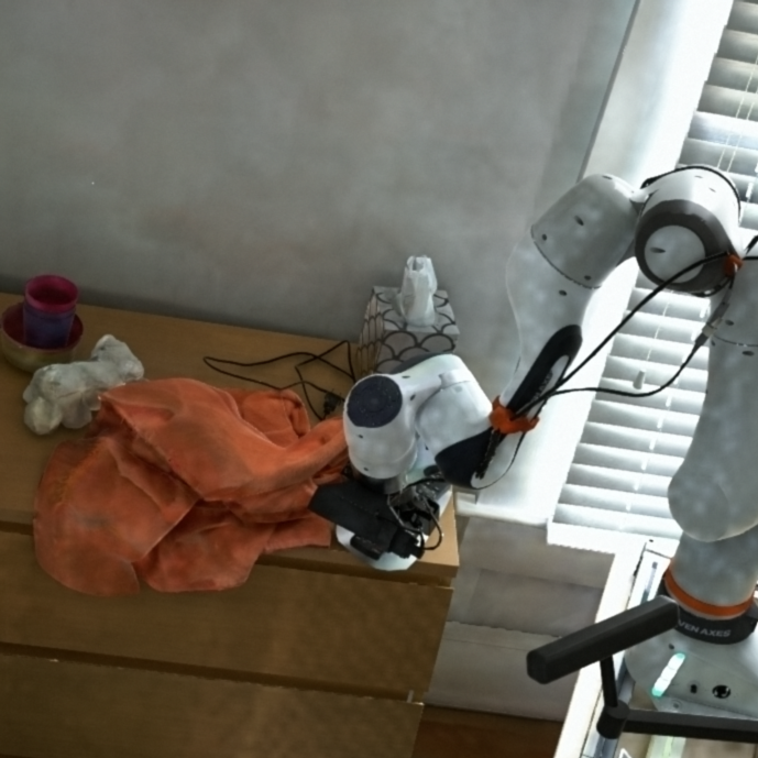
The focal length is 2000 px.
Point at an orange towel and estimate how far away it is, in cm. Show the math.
Location: (215, 470)
Edge pixels: (185, 378), (196, 590)
Span in the image = sqrt((196 - 185)**2 + (590 - 378)**2) = 212 px
Actual span ~ 30.0 cm
Depth = focal length * actual span / span in the image = 2000 * 30.0 / 212 = 283.0 cm
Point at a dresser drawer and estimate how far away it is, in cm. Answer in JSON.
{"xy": [229, 721], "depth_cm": 291.6}
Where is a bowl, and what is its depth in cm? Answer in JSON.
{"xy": [22, 355], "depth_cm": 284.3}
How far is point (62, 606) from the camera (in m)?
2.761
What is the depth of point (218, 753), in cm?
295.8
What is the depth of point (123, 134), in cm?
287.9
